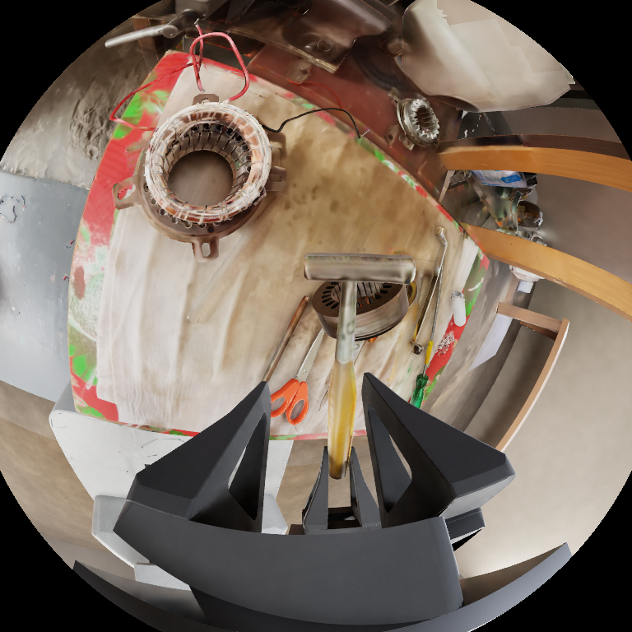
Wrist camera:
1. What's the distance from my viewpoint to the small orange handled scissors seen at (295, 387)?
302 mm
2. Along the optical axis, what's the offset from the brown rod seen at (280, 349) to the white thread roll seen at (458, 296)?
110 mm
3. Tell me how far into the scene the wooden handled hammer seen at (366, 265) sits, measured from the camera.
130 mm
